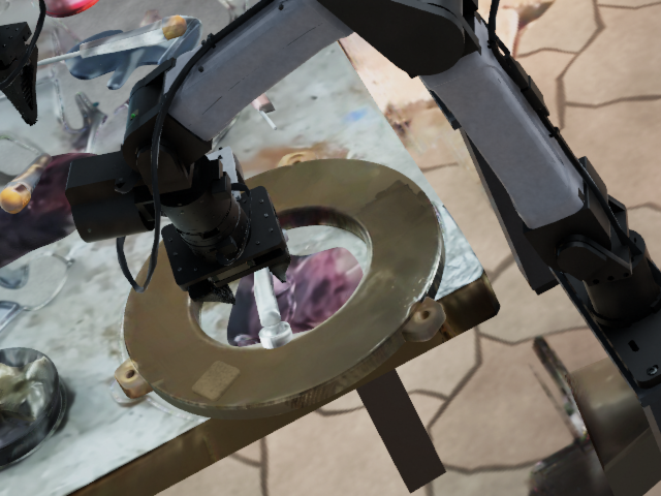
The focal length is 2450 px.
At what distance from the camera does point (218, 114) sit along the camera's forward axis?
1998 mm

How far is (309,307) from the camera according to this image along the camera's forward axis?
2303mm

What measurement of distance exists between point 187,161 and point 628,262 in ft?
1.270

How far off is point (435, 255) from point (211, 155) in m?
0.237

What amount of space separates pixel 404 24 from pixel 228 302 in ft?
1.391

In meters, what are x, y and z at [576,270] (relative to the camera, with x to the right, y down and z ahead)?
(0.209, 0.019, 2.077)

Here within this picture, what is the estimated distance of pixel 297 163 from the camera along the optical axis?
245.6 centimetres

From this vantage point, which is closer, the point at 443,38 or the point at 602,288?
the point at 443,38

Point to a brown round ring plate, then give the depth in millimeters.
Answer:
(166, 354), 2321 millimeters

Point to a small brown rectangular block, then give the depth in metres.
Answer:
(220, 379), 2.261 metres

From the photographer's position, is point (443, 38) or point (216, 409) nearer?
point (443, 38)

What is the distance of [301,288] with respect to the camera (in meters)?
2.324

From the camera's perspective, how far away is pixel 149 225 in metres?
2.099

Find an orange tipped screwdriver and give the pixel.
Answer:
[21,192]

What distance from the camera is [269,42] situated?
6.400 ft

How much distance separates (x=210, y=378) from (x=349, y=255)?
0.634 ft

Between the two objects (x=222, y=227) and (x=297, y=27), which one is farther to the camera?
(x=222, y=227)

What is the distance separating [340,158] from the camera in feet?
8.000

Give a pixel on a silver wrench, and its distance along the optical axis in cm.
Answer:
[268,313], 227.5 cm

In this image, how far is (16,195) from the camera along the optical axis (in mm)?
2537

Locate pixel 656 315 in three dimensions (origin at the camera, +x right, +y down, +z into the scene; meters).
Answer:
(0.284, 0.059, 2.137)
